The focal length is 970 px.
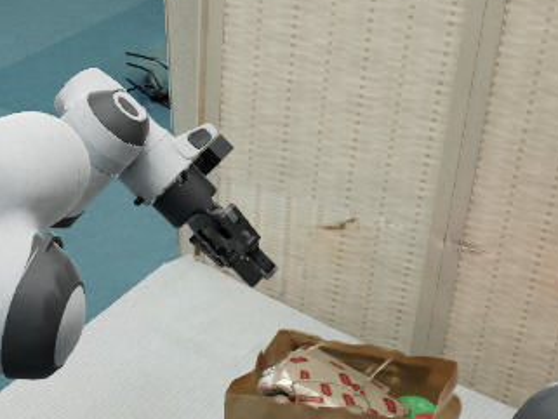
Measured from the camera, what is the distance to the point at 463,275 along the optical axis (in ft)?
5.744

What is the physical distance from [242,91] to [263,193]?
0.209m

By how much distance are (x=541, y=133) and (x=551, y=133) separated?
16 mm

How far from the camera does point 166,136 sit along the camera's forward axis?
47.69 inches

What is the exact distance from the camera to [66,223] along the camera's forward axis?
1147 mm

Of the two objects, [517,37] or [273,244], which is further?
[273,244]

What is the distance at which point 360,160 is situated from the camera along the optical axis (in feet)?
5.611

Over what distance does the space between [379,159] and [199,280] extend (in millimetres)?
462

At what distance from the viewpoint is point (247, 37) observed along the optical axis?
166.6 centimetres

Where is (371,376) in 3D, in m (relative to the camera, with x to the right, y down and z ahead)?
(0.126, 0.229, 1.346)

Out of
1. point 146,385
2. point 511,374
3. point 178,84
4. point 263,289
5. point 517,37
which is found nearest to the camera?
point 517,37

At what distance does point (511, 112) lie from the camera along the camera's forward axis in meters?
1.559

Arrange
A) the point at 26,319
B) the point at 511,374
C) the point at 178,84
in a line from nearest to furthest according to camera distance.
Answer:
1. the point at 26,319
2. the point at 511,374
3. the point at 178,84

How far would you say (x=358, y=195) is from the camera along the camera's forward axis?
5.737 feet

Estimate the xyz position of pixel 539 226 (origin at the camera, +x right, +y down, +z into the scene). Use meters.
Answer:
(0.430, 0.029, 1.638)

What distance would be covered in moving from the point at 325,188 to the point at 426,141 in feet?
0.711

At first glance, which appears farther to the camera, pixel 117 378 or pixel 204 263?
pixel 204 263

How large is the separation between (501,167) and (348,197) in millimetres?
283

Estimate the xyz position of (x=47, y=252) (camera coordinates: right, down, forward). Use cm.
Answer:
(-18.5, 3.5, 76.9)

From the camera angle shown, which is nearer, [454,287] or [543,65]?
[543,65]

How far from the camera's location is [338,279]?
1863mm

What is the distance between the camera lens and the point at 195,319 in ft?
5.981

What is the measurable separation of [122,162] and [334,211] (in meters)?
0.722
